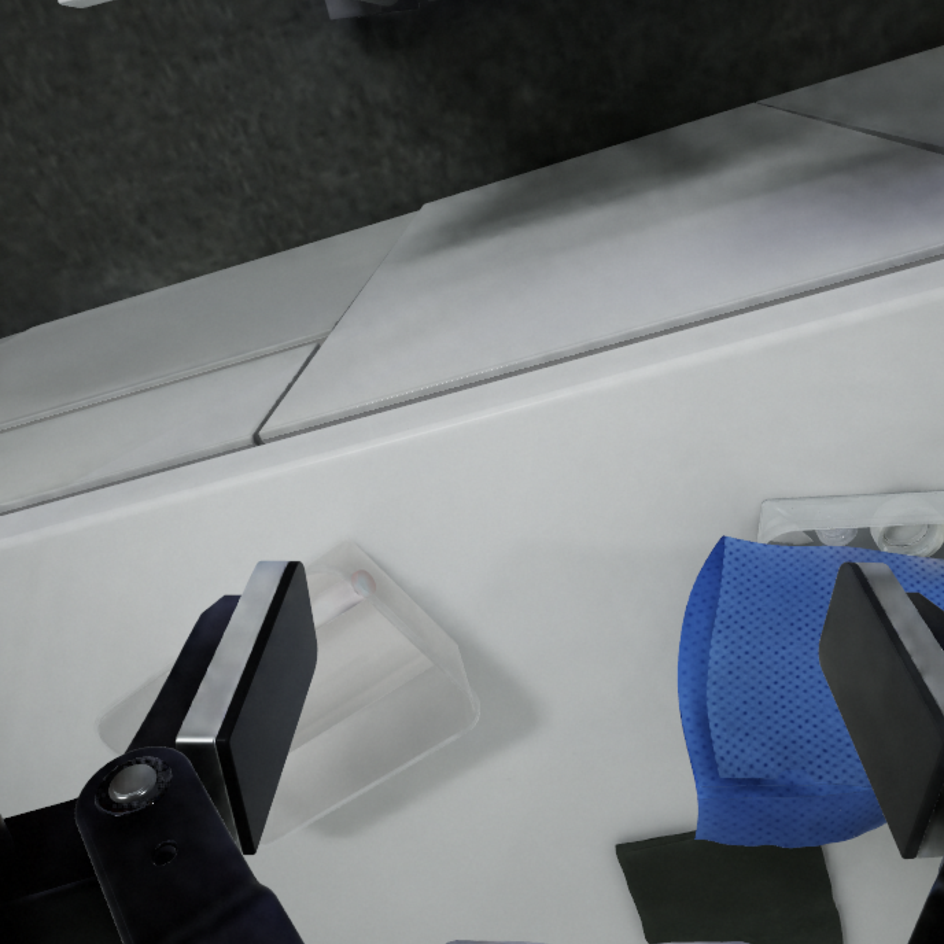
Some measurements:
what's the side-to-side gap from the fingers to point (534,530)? 0.3 cm to the left.
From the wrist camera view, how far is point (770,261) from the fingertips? 35.7 cm.
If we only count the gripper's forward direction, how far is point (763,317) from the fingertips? 24.4 cm.
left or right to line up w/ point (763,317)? Right.
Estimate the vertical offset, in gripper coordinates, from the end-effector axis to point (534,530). 14.9 cm down.
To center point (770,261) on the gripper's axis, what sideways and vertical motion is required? 12.9 cm to the right and 4.7 cm down.
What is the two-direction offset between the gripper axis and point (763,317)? 10.3 cm to the right and 4.8 cm down.
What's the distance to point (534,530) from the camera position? 40.4 cm.
